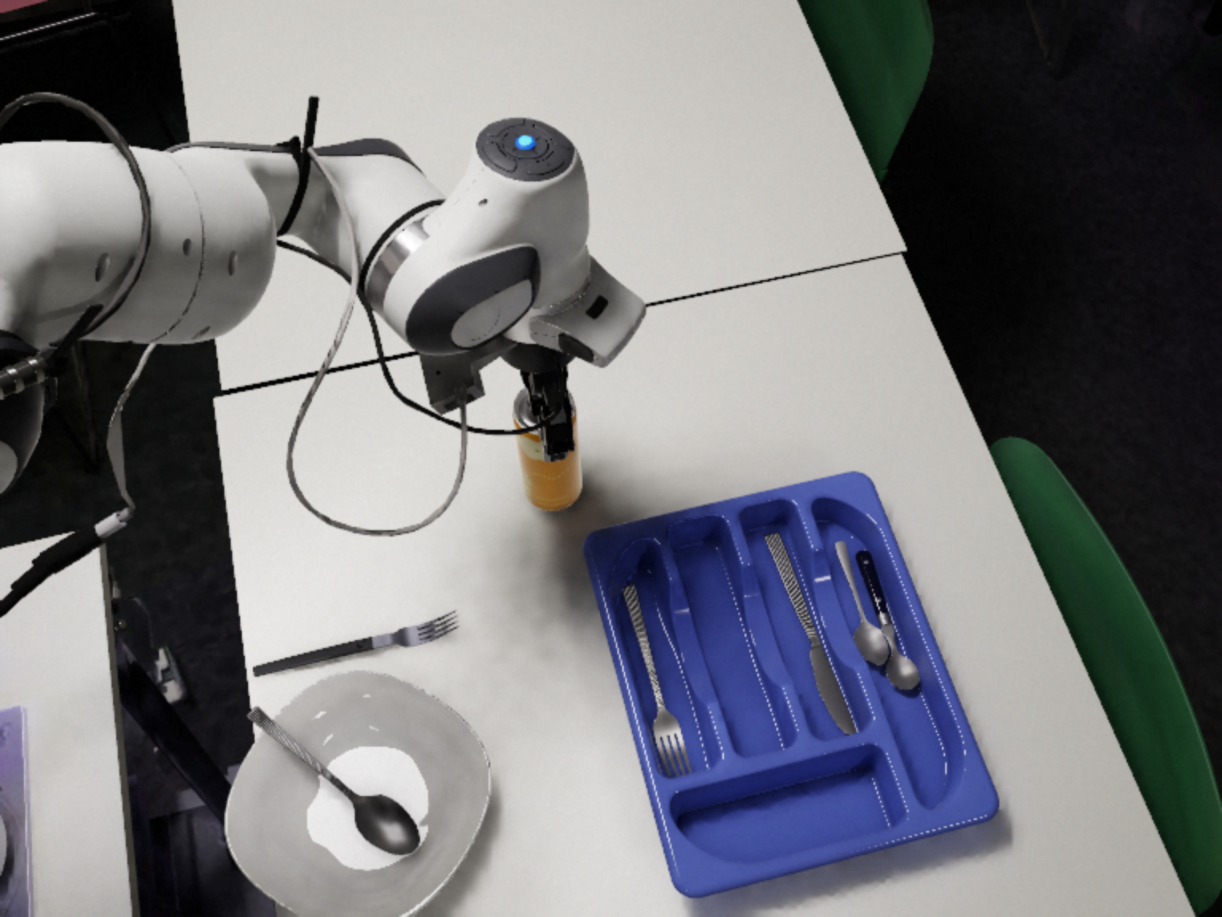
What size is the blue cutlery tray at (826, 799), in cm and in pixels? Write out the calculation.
True span: about 34.4 cm
Opposite edges: (742, 496), (840, 861)
Apparent span = sqrt((840 - 742)^2 + (861 - 496)^2) = 378 px
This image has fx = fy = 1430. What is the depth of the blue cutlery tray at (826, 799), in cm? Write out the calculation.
Depth = focal length * true span / apparent span = 1430 * 34.4 / 378 = 130.1 cm
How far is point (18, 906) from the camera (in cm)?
117.9
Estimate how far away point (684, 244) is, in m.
1.557
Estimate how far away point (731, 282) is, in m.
1.530
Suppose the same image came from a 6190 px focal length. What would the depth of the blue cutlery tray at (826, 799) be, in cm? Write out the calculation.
Depth = focal length * true span / apparent span = 6190 * 34.4 / 378 = 563.3 cm
